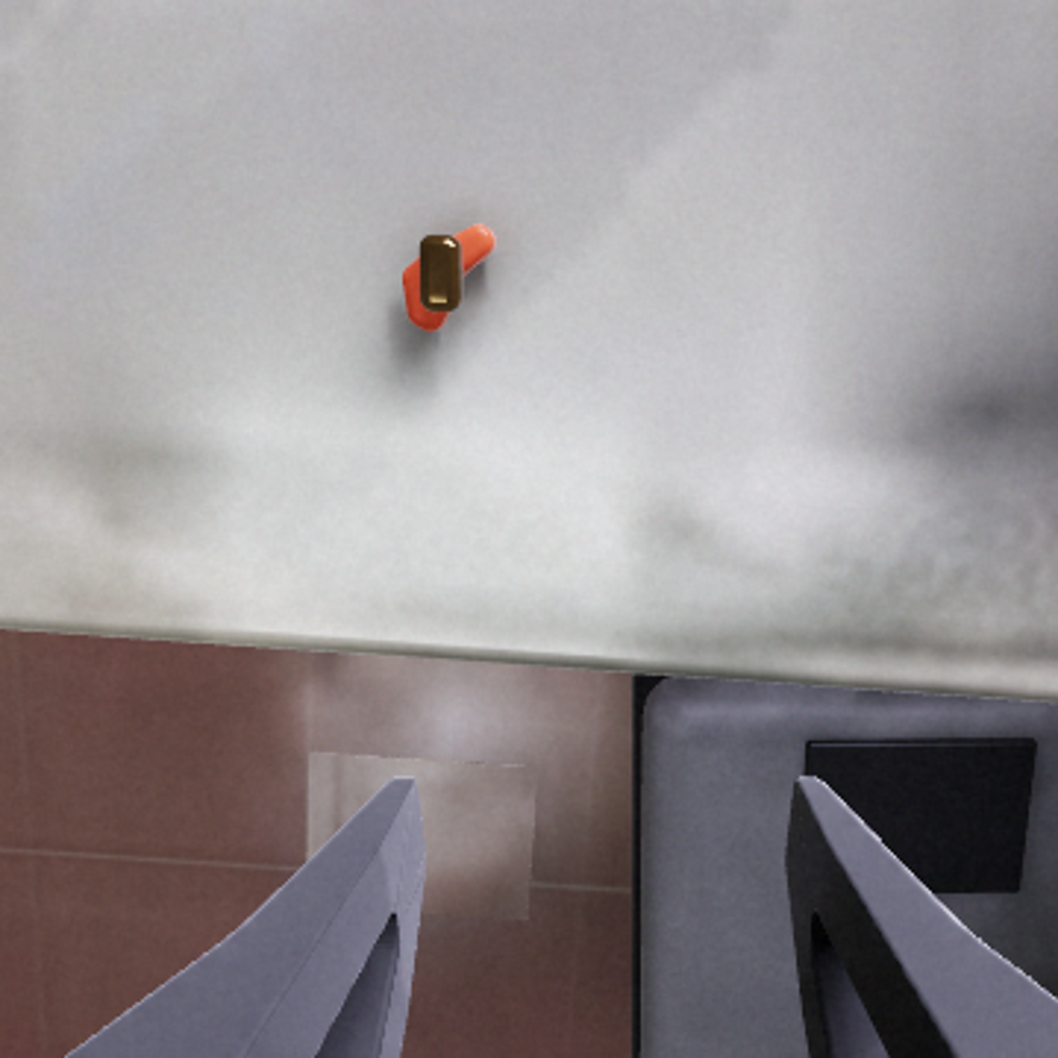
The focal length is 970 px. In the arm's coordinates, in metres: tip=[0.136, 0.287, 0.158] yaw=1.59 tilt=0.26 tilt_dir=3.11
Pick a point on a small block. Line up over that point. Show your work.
Small block: at (439, 254)
Spot straight below the gripper: (603, 578)
Offset right in the image ≈ -0.030 m
Offset up in the image ≈ 0.067 m
Image right, in the arm's axes = (cos(yaw), sin(yaw)) = (cos(1.59), sin(1.59)) = (-0.019, 1.000)
Image up, in the arm's axes = (-sin(yaw), cos(yaw)) = (-1.000, -0.019)
Move = offset right × image right + offset up × image up = -0.030 × (-0.019, 1.000) + 0.067 × (-1.000, -0.019) = (-0.066, -0.031) m
Target = tip + move = (0.136, 0.287) + (-0.066, -0.031) = (0.070, 0.256) m
Distance to move = √((-0.066)² + (-0.031)²) = 0.073 m
Lined up already (within 0.02 m)? 0.073 ≥ 0.02, so no
